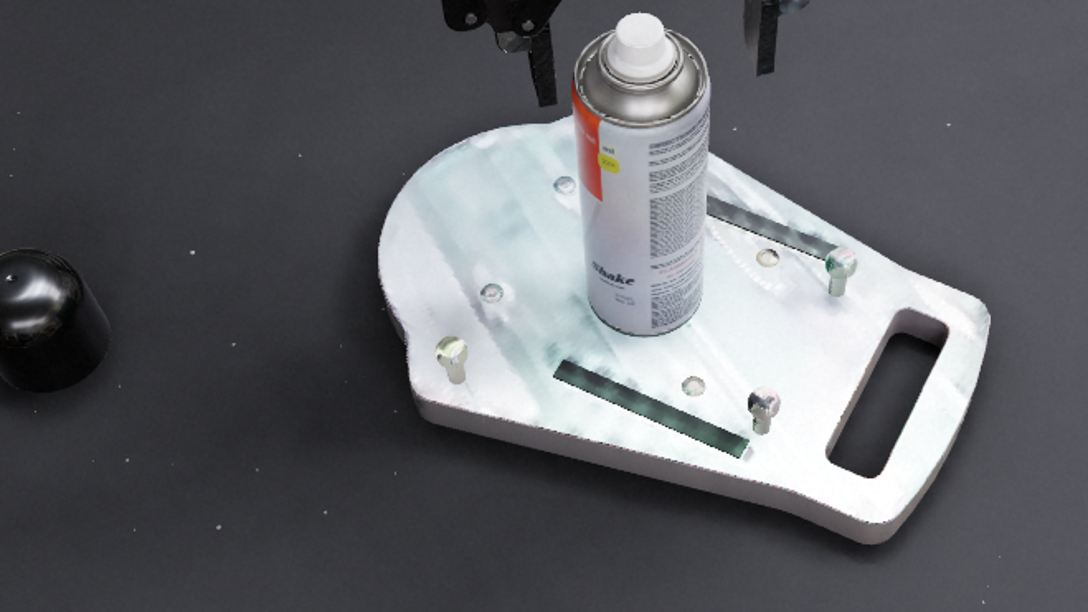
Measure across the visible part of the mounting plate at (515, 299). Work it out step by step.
Physical size ≈ 27.8 cm
Edge pixels: (381, 234), (970, 399)
Size in pixels = √((970 - 381)² + (399 - 234)²) = 612 px
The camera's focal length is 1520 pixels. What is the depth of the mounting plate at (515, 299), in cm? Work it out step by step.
Depth = focal length × physical size / size in pixels = 1520 × 27.8 / 612 = 69.0 cm
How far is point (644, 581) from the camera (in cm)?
63.4
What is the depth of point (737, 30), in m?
0.800
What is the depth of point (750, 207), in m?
0.712
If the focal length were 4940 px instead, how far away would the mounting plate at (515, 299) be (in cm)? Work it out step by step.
Depth = focal length × physical size / size in pixels = 4940 × 27.8 / 612 = 224.4 cm
